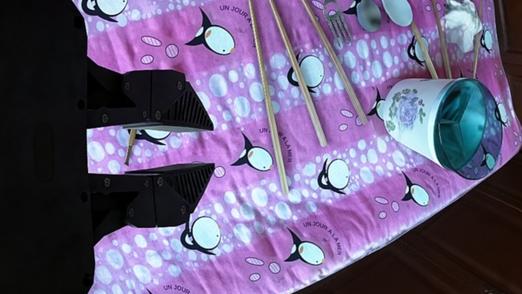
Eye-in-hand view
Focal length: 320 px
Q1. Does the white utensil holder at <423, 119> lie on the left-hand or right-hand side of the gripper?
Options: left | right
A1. right

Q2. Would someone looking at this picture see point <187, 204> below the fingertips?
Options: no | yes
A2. yes

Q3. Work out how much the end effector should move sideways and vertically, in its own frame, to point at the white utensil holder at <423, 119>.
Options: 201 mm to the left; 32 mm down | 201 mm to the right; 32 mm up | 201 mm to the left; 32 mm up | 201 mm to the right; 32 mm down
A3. 201 mm to the right; 32 mm up

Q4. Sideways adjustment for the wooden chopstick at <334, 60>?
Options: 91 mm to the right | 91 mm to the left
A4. 91 mm to the right

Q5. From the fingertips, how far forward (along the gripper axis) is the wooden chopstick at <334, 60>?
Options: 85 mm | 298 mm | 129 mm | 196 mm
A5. 196 mm

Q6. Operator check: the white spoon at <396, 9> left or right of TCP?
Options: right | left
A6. right

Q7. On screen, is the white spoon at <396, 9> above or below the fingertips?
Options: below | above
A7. above

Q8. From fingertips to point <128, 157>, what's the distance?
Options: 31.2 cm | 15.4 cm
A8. 15.4 cm

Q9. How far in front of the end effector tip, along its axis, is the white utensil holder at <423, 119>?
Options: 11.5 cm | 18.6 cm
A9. 18.6 cm

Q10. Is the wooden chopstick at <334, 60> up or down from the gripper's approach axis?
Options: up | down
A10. up

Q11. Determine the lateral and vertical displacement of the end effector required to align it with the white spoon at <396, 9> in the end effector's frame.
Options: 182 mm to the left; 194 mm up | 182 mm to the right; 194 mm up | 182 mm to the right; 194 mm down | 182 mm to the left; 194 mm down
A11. 182 mm to the right; 194 mm up

